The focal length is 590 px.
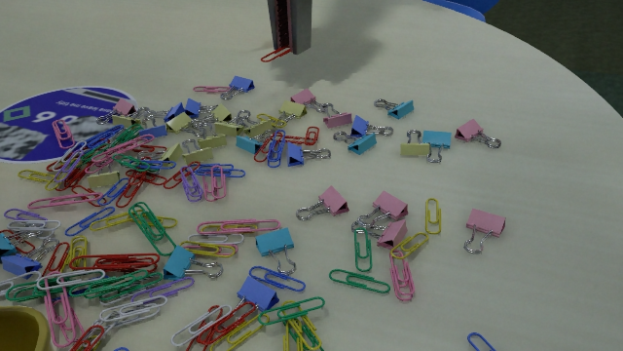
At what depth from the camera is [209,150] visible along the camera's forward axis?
0.413m

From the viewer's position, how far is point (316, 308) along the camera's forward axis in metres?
0.284

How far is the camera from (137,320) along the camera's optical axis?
0.294m

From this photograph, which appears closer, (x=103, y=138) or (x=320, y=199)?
(x=320, y=199)

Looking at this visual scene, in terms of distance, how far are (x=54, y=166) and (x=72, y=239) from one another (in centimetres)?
8.6

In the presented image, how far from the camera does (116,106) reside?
481 millimetres

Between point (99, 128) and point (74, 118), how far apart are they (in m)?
0.032

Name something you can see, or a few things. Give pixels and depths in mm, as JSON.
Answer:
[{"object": "yellow paper clip", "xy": [240, 326], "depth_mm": 287}, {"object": "pink binder clip", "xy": [119, 109], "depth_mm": 478}, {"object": "blue binder clip", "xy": [253, 293], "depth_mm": 300}, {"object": "yellow binder clip", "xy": [230, 128], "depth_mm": 436}, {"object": "green paper clip", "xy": [98, 281], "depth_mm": 308}]

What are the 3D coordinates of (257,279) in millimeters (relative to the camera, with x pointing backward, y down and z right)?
(-314, 55, -29)

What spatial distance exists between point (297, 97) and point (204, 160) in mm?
100

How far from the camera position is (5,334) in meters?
0.178

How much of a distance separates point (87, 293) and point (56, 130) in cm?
19.7

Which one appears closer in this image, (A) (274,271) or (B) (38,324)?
(B) (38,324)

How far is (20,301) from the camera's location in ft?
1.004

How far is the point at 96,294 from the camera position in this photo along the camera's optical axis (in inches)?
11.91

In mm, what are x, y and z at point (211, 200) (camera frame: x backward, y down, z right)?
(-372, 16, -63)

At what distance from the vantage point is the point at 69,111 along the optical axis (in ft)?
1.600

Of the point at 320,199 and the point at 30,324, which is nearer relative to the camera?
the point at 30,324
